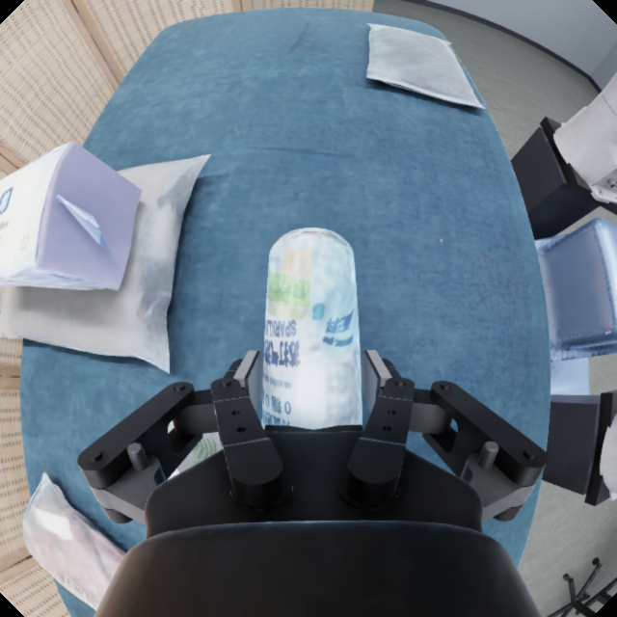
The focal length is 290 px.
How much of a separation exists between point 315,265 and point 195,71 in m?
0.491

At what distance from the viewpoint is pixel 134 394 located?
0.828 feet

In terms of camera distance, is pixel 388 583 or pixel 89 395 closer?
pixel 388 583

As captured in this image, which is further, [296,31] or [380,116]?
[296,31]

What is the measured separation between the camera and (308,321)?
142mm

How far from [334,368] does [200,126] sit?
1.234 ft

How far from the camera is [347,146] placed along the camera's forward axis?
0.316 m

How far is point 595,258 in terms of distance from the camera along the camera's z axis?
299mm

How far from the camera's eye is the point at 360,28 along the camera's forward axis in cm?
40.2

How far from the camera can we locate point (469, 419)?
3.16 inches

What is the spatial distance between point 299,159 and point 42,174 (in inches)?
10.57

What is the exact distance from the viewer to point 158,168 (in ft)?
0.874

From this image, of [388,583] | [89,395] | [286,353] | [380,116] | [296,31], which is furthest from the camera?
[296,31]

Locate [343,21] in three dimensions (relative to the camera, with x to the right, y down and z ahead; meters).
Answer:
(0.078, -0.633, 0.410)

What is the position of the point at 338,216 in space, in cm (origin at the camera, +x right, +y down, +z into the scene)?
(3.2, -9.7, 29.4)

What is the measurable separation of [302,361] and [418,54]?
536mm

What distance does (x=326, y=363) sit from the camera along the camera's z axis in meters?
0.136
